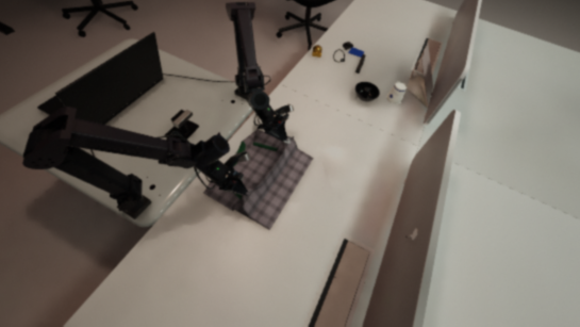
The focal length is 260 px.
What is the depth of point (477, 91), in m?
1.414
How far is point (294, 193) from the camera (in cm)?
94.9
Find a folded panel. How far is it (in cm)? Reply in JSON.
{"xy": [414, 86], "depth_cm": 137.1}
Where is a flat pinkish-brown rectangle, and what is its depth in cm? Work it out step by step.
Pixel: (332, 312)
Edge pixels: (331, 283), (355, 293)
Span in the image = √((355 − 331)² + (293 − 283)²) = 26 px
Real span ≈ 7.6 cm
Distance = focal length × real span / span in the image = 260 × 7.6 / 26 = 76.0 cm
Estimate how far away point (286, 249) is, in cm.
83.3
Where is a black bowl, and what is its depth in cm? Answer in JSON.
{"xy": [359, 90], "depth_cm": 130.1}
